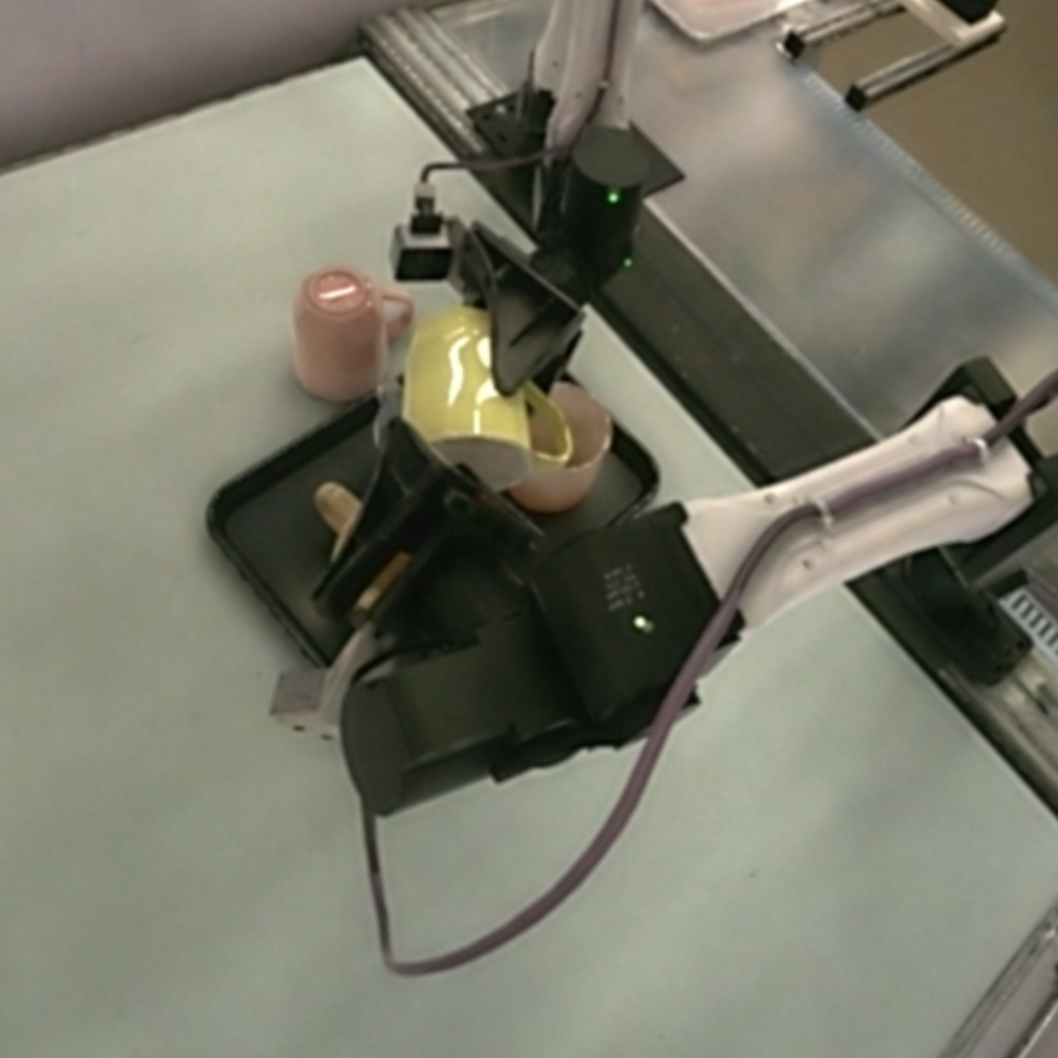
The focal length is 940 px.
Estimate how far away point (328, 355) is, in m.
0.814
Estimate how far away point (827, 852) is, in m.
0.746
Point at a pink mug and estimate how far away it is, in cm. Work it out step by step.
Position in the image: (334, 318)
Endpoints: (293, 313), (387, 355)
Size in pixels = sqrt((387 - 293)^2 + (355 - 313)^2) = 103 px
Real size: about 9.2 cm
Depth = focal length * real size / size in pixels = 940 * 9.2 / 103 = 84.0 cm
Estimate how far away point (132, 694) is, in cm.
70.3
